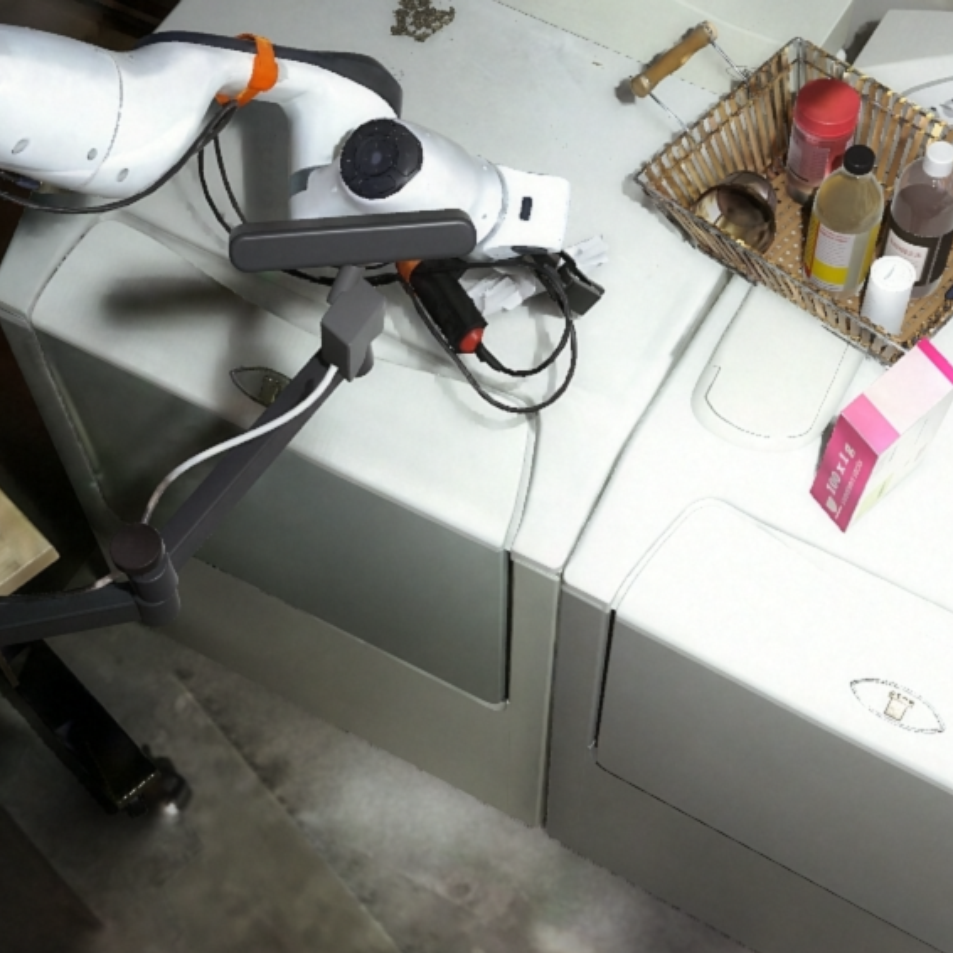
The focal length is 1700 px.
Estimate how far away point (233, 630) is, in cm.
230.7
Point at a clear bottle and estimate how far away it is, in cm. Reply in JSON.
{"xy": [844, 206], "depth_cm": 156.5}
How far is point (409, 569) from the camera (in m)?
1.821
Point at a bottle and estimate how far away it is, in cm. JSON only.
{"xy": [931, 233], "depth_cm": 158.6}
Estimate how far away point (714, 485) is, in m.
1.609
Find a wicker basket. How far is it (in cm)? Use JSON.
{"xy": [923, 324], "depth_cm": 165.3}
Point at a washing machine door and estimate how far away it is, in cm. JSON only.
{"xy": [755, 721], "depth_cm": 166.8}
